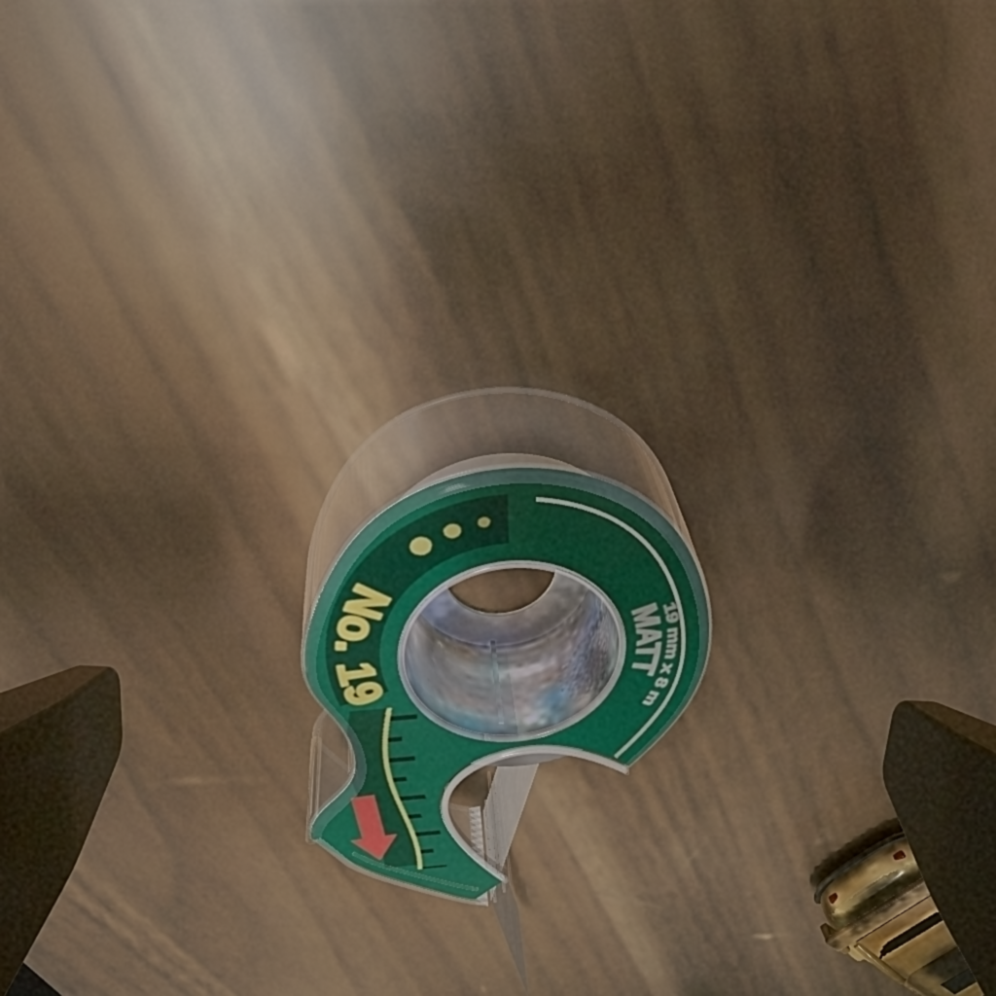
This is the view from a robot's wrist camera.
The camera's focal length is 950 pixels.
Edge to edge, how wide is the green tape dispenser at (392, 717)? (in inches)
2.2 in
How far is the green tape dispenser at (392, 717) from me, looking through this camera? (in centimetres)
13.2 cm
